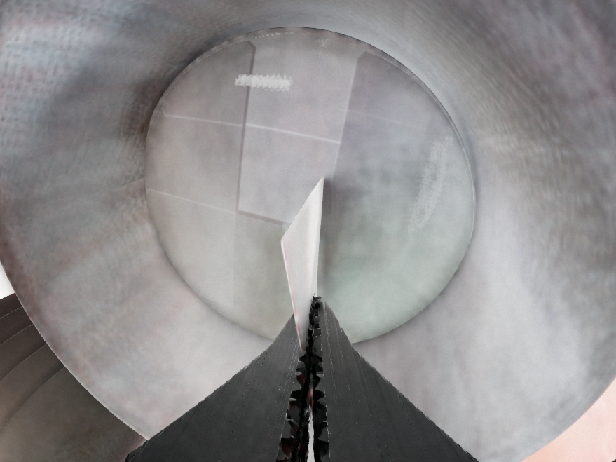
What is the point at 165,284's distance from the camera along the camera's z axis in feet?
0.789

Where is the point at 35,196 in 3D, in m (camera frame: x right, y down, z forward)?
(-0.165, -0.019, 0.121)

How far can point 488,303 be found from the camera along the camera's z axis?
0.135 meters

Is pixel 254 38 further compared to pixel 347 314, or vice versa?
pixel 347 314

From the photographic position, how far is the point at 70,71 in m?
0.099

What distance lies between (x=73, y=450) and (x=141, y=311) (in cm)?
15.5

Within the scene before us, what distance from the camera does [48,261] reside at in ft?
0.454

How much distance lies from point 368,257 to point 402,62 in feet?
0.449

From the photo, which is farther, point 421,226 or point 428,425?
point 421,226

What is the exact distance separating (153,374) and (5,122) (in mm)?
202

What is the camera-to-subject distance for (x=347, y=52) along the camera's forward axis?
0.146 meters

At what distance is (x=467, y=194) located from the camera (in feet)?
0.543

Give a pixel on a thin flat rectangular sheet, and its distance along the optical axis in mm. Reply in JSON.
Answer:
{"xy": [303, 269], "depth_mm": 72}

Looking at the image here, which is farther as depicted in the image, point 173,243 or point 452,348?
point 173,243

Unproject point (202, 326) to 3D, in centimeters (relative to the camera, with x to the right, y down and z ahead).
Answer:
(-9.7, 8.9, 24.9)

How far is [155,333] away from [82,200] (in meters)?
0.123

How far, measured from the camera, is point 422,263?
194 mm

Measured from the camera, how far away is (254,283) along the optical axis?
9.41 inches
